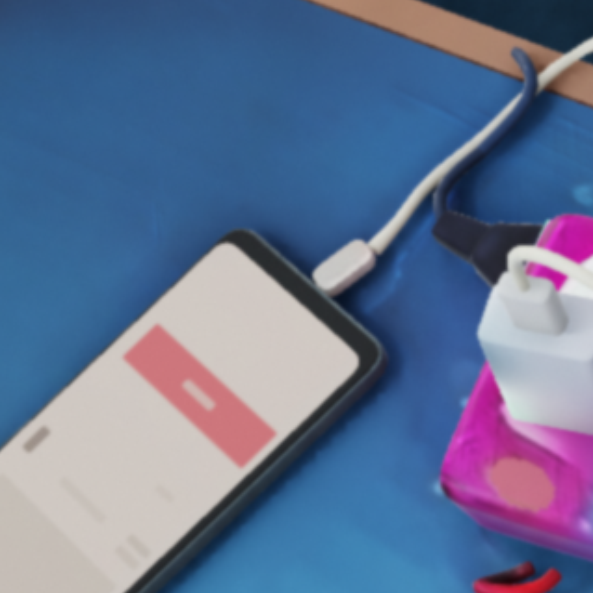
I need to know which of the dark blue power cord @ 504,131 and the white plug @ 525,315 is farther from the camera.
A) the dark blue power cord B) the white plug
A)
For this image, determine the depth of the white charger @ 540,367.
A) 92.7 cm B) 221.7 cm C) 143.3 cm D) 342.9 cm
A)
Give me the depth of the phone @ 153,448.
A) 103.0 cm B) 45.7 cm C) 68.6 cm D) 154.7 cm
A)
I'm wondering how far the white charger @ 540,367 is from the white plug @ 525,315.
2.2 cm
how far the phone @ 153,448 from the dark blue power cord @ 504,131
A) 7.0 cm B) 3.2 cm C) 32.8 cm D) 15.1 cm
D)
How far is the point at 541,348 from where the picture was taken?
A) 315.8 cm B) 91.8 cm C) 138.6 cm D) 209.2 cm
B)
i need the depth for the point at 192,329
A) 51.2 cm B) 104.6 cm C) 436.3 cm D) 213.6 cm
B)
